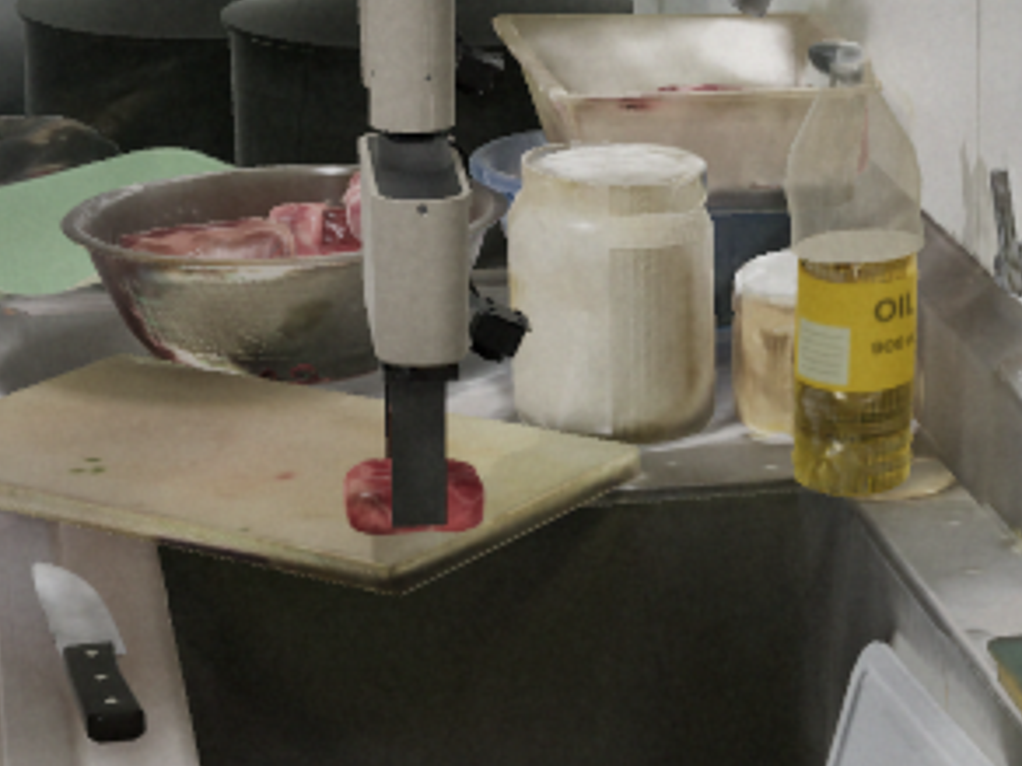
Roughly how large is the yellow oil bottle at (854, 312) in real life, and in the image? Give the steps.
True size: about 23.4 cm
Endpoints: (854, 63), (854, 496)
Apparent size = 496 - 63 = 433 px
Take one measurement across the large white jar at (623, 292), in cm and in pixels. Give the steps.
True size: about 11.4 cm
Endpoints: (511, 295), (713, 291)
Apparent size = sqrt((713 - 511)^2 + (295 - 291)^2) = 202 px
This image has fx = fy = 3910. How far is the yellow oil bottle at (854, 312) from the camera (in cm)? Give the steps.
Distance from the camera = focal length * true size / apparent size = 3910 * 23.4 / 433 = 211.3 cm
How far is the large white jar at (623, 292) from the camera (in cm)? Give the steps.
Distance from the camera = focal length * true size / apparent size = 3910 * 11.4 / 202 = 220.7 cm
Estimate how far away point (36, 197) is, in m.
2.785
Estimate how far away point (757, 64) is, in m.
2.499
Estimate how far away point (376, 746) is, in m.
2.132
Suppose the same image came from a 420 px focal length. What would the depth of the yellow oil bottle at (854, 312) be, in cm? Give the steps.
Distance from the camera = focal length * true size / apparent size = 420 * 23.4 / 433 = 22.7 cm
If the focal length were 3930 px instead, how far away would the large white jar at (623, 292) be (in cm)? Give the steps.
Distance from the camera = focal length * true size / apparent size = 3930 * 11.4 / 202 = 221.8 cm
